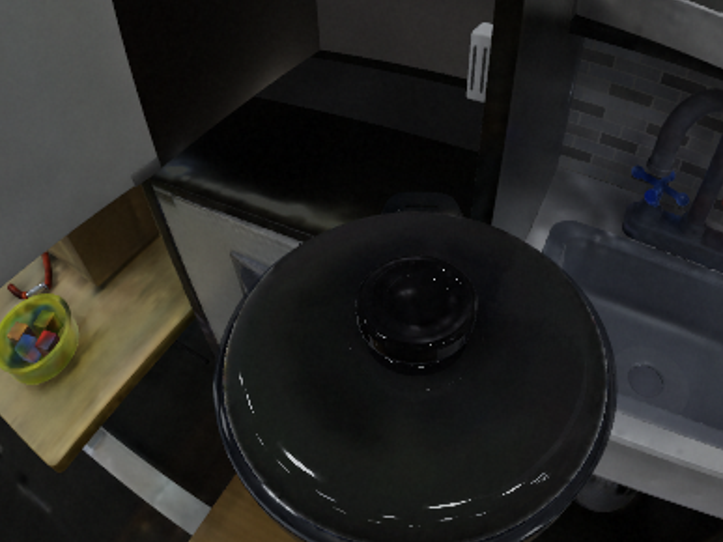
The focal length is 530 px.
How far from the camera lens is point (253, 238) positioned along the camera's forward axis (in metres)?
0.389

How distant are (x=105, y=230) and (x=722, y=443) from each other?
717mm

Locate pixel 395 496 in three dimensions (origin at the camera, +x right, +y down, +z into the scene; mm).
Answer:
(7, 53, 115)

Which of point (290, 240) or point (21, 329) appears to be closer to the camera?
point (290, 240)

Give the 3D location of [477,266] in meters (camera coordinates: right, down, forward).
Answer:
(0.036, -0.001, 0.159)

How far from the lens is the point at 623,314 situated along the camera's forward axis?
472 millimetres

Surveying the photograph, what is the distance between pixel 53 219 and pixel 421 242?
31.2 centimetres

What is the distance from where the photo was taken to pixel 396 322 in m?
0.129

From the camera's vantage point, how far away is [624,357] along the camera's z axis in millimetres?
438

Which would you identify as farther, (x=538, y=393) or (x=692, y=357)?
(x=692, y=357)

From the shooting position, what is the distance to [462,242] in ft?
0.548

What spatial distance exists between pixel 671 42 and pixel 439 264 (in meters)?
0.259

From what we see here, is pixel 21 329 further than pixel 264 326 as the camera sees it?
Yes

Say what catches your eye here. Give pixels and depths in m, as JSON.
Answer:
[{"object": "black pot lid", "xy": [439, 455], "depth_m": 0.121}]

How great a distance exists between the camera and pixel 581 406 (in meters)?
0.126

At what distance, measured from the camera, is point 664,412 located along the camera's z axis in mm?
325

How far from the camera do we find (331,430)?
127 millimetres

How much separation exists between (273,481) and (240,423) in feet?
0.062
